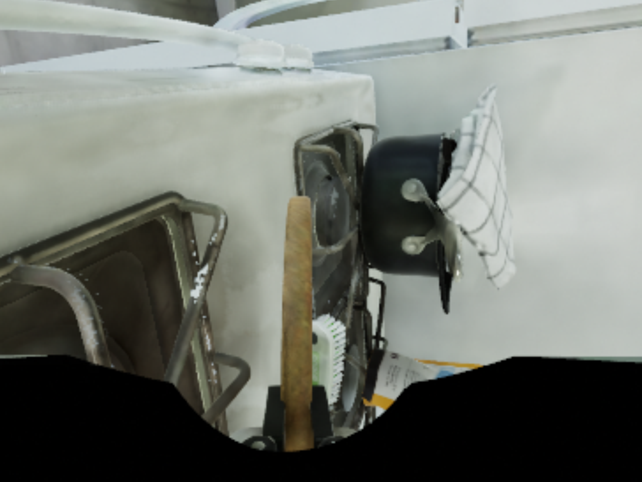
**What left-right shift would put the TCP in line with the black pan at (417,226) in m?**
Measured sideways from the fingers, the position of the black pan at (417,226) is 0.128 m to the right.

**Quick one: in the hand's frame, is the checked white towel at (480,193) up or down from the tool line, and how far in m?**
In the tool frame, the checked white towel at (480,193)'s up/down displacement from the approach line is 0.074 m up.

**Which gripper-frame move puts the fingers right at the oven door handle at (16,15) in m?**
I can touch the oven door handle at (16,15) with my fingertips by moving 0.184 m to the left, 0.199 m up and 0.143 m forward.

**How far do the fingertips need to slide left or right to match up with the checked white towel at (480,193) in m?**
The off-center distance of the checked white towel at (480,193) from the gripper centerline is 0.173 m to the right.

